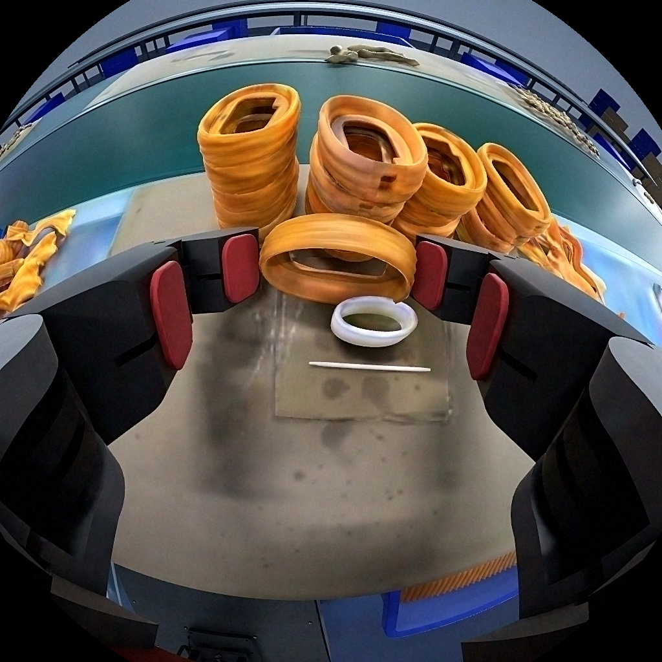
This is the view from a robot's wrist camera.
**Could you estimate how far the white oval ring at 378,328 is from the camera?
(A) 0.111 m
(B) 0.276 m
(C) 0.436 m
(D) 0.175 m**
D

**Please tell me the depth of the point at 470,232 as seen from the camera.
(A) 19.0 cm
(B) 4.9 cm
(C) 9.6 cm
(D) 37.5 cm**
A

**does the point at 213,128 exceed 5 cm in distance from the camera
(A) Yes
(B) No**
A

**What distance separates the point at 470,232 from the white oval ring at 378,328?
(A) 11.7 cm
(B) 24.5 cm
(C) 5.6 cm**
A

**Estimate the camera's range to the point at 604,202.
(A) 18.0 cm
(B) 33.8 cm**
B

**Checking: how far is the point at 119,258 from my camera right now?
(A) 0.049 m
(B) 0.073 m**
B

